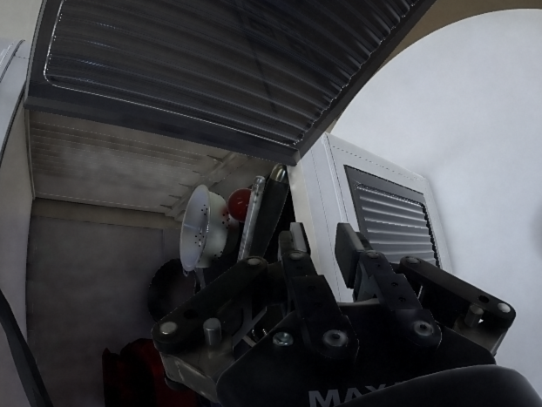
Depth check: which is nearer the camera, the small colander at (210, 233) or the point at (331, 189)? the point at (331, 189)
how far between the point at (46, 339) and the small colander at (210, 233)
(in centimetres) approx 26.0 cm
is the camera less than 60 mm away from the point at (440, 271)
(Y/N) N
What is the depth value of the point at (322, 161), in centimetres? Somewhere near 26.0 cm.
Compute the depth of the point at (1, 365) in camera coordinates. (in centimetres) It's about 12.2 cm away.
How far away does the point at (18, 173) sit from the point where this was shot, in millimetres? Maybe 201 mm.
